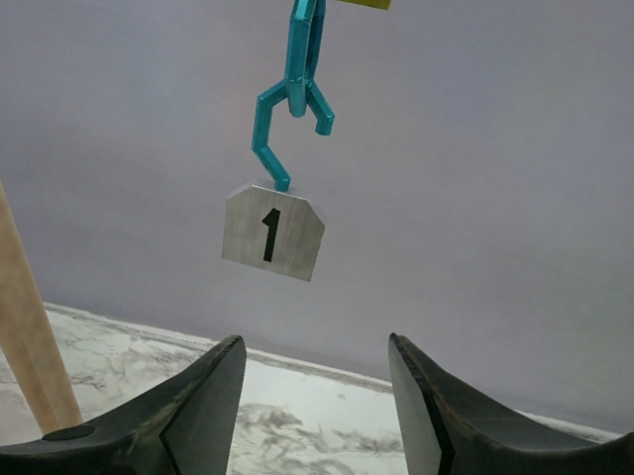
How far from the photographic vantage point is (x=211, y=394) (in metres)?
0.108

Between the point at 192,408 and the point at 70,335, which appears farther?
the point at 70,335

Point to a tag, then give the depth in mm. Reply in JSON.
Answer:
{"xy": [254, 237], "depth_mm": 139}

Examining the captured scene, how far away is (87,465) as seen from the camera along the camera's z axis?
5.7 cm

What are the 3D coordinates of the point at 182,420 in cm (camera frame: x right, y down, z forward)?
(-3.0, 4.0, 8.9)

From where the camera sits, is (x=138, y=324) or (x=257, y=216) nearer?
(x=257, y=216)

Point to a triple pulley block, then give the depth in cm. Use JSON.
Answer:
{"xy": [305, 51], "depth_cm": 9.3}

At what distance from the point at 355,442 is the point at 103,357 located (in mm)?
341

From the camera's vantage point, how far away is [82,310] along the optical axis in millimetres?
585

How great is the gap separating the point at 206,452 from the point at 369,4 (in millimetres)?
118

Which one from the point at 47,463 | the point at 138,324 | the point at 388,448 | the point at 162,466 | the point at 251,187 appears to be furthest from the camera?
the point at 138,324

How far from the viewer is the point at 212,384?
0.356 ft

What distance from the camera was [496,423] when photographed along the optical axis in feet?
0.240

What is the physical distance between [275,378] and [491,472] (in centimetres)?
51.3

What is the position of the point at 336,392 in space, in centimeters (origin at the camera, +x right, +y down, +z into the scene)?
(2.6, 20.9, 54.0)

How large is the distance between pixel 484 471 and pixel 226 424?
0.083 m

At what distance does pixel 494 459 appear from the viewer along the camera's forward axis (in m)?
0.059

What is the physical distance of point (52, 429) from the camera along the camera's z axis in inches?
10.06

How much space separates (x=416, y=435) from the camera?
4.01 inches
